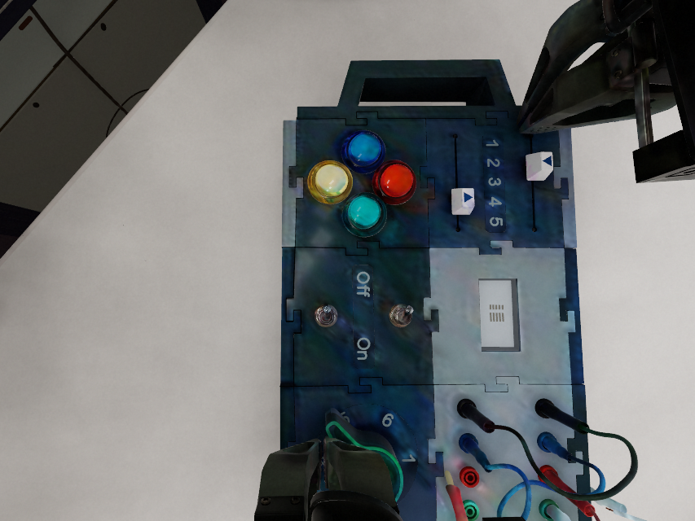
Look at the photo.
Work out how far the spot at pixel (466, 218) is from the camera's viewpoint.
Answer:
9.1 inches
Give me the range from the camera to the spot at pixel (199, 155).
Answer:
11.4 inches
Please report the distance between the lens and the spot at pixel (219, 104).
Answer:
11.6 inches
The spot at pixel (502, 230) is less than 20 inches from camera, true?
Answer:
Yes
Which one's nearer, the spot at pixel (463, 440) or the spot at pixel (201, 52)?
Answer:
The spot at pixel (463, 440)
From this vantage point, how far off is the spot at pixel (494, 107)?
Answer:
9.4 inches
